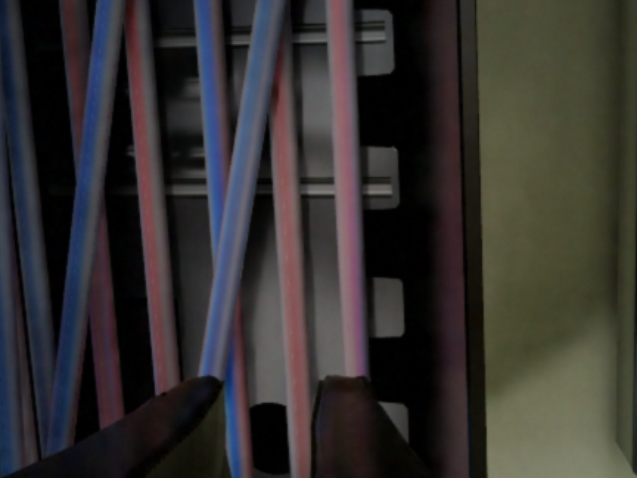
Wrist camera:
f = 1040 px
Guess how far the pink-striped straw located at [161, 353] is from the lens.
[A] 13.3 cm [B] 23.6 cm [C] 4.3 cm [D] 7.5 cm
[B] 23.6 cm
Tell me the distance from the viewpoint to the point at [292, 64].
[A] 44.8 cm [B] 21.6 cm
[B] 21.6 cm
How much distance lies between the point at [145, 118] and the pink-striped straw located at [161, 353], point to point?
[A] 8.7 cm [B] 3.2 cm [C] 5.2 cm [D] 14.4 cm
[C] 5.2 cm
Find which of the point at [267, 297] and the point at [597, 450] lies farther from the camera.
[A] the point at [597, 450] [B] the point at [267, 297]
[A] the point at [597, 450]
Out of the point at [493, 186] and the point at [145, 118], which is closer in?
[A] the point at [493, 186] [B] the point at [145, 118]
[B] the point at [145, 118]
Give me the range from the camera to the point at [577, 329].
[A] 66.3 cm [B] 30.3 cm
[B] 30.3 cm
Find the distance between the point at [369, 47] and the camera.
[A] 21.4 cm [B] 14.2 cm
[A] 21.4 cm
